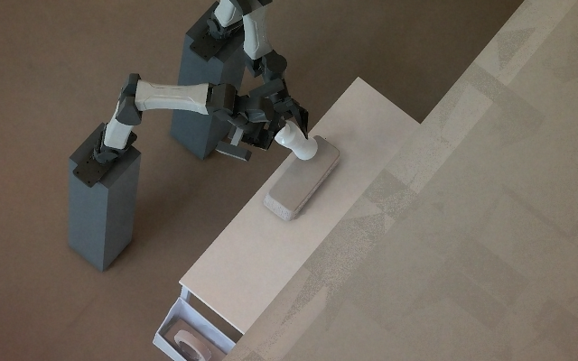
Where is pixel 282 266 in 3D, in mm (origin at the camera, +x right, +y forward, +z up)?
(-18, 4442, -233)

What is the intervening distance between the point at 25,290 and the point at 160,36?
0.979m

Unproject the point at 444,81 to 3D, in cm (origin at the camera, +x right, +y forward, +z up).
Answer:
(52.6, 554.9, 33.4)

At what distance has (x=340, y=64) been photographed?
217.41 inches

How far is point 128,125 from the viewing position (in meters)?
4.218

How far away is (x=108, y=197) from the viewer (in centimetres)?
452.9

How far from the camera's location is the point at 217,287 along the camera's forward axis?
439.8 cm

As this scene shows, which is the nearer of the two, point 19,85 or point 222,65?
point 222,65

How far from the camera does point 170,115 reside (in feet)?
17.649

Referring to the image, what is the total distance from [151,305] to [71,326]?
255mm

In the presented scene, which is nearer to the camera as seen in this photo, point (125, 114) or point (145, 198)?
point (125, 114)

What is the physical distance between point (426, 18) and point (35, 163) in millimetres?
1424

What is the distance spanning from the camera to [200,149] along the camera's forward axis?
5.269 metres

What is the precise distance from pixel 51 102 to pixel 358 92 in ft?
3.892

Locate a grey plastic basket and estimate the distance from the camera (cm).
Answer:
[291,197], 444.9 cm

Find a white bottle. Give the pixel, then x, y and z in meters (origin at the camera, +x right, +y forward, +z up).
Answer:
(311, 145), at (0.060, 4.431, 0.094)

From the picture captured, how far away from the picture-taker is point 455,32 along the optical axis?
5.620 m

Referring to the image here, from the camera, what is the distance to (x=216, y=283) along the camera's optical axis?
4.401 meters

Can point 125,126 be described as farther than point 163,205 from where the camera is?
No
